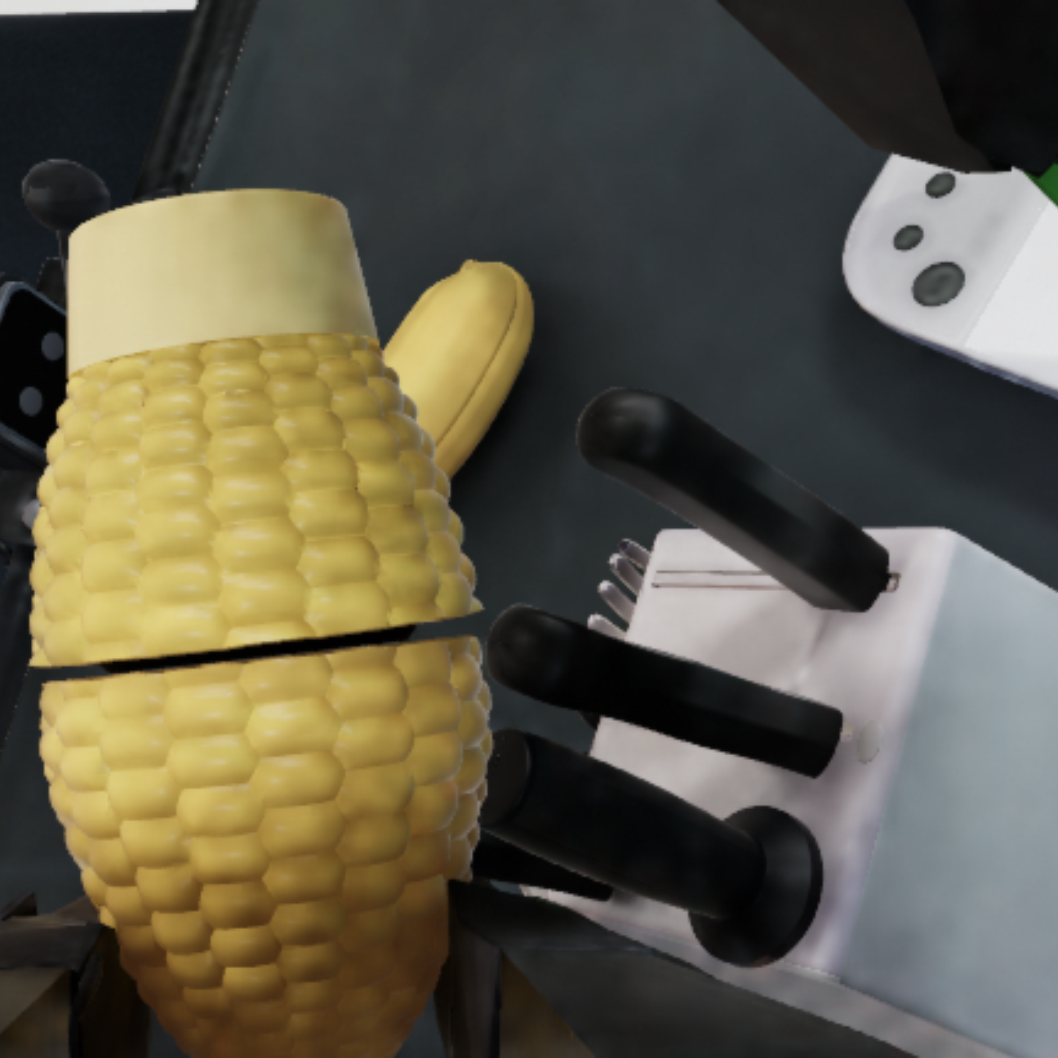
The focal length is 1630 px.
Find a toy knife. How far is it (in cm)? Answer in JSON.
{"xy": [652, 424], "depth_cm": 22.2}
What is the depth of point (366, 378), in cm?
13.7
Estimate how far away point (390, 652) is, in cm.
12.9
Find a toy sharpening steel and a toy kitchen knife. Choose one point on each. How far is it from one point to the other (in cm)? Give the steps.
Toy sharpening steel: pixel (738, 882), depth ≈ 22.9 cm
Toy kitchen knife: pixel (630, 686), depth ≈ 22.0 cm
Offset across the image ≈ 3.3 cm
Depth offset = 22.9 − 22.0 = 0.9 cm
Distance = √(offset across the image² + depth offset²) = √(3.3² + 0.9²) = 3.4 cm
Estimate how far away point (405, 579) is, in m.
0.130
